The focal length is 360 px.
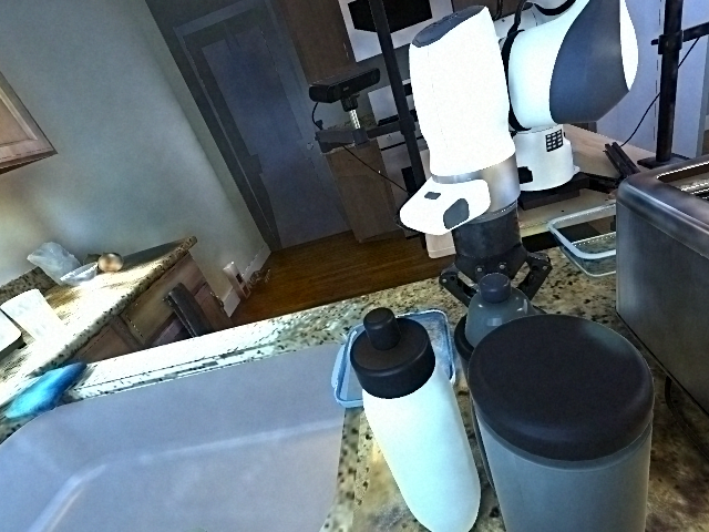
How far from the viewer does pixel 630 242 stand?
368mm

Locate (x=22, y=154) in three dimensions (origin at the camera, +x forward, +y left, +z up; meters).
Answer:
(1.408, 1.213, 0.409)

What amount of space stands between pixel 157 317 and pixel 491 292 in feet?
4.833

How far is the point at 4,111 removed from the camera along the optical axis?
1.401 meters

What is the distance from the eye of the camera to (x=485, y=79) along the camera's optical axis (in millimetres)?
304

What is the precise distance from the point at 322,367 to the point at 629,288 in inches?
20.97

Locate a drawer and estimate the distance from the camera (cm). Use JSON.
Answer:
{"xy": [145, 311], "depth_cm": 137.9}

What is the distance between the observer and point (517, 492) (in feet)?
0.534

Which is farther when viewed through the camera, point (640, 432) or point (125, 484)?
point (125, 484)

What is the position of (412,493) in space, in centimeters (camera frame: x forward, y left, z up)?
(28.1, -4.7, -17.9)

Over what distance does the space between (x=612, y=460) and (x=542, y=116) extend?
32.9 centimetres

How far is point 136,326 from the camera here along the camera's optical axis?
1.326m

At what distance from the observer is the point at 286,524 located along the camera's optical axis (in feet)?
2.083

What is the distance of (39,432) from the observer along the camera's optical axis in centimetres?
83.5

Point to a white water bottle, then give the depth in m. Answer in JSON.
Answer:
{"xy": [447, 464], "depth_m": 0.261}

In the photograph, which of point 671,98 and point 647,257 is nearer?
point 647,257

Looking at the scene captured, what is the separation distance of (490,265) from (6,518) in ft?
3.388

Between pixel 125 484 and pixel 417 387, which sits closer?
pixel 417 387

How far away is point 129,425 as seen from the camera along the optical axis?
84.6 centimetres
